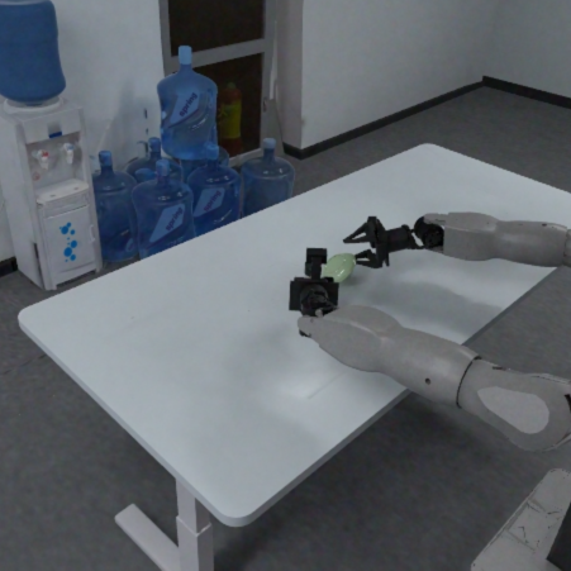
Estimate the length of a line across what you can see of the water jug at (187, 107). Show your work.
True size ≈ 51.3 cm
Edge pixels: (187, 45), (187, 159)
Size in the image = 159 - 45 = 114 px
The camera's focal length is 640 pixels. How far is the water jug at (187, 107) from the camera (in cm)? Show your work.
Distance = focal length × true size / size in the image = 640 × 51.3 / 114 = 288.0 cm
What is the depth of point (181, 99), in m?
2.929
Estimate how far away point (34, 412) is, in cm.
227.2
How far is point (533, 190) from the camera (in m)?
2.160
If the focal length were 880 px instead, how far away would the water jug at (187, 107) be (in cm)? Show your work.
Distance = focal length × true size / size in the image = 880 × 51.3 / 114 = 396.0 cm
